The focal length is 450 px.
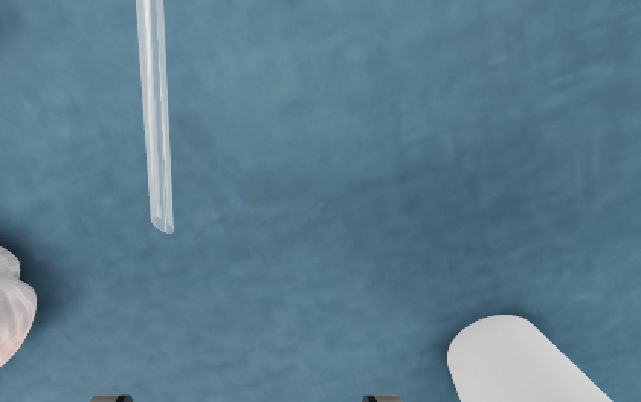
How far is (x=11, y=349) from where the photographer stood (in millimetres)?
196

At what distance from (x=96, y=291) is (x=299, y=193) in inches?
4.92

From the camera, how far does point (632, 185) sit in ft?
0.794

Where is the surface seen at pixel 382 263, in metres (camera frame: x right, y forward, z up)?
(0.032, 0.245, -0.034)

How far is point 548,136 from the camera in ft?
0.745

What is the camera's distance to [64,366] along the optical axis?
0.251 m

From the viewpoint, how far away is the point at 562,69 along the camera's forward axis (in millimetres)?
215

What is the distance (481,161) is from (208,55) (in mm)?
136

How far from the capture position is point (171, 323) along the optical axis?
24.7cm

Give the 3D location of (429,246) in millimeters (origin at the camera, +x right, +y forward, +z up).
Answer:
(56, 244, -25)

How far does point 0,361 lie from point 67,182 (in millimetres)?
91

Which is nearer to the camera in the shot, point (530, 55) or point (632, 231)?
point (530, 55)

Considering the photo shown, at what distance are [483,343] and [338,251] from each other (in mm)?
94

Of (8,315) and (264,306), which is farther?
(264,306)

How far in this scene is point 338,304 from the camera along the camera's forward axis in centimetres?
25.3

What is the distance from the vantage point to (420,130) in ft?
0.718

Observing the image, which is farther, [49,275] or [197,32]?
[49,275]
